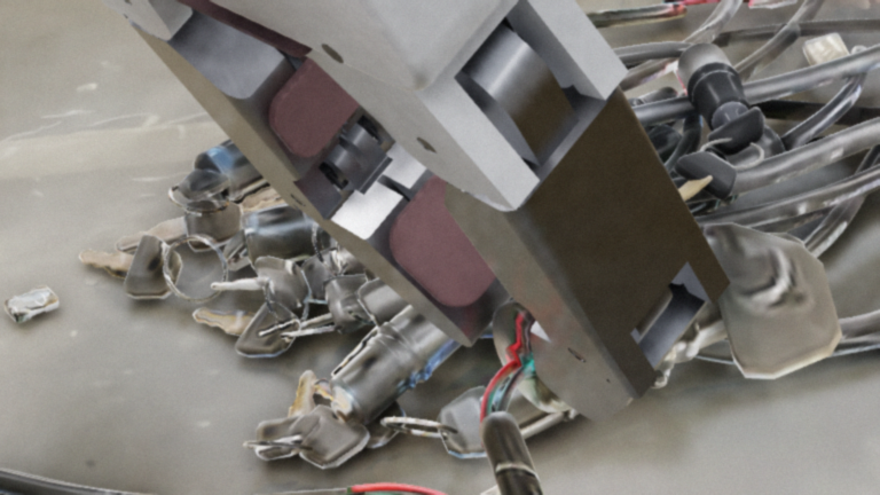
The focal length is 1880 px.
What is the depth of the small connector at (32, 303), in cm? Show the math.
Real span ~ 2.0 cm
Endpoints: (8, 313), (55, 294)
Span in pixels = sqrt((55 - 8)**2 + (313 - 294)**2) = 51 px
Depth = focal length * real span / span in pixels = 1880 * 2.0 / 51 = 73.7 cm
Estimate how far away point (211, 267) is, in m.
0.775
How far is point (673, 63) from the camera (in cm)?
82.7
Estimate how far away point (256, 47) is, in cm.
44.7
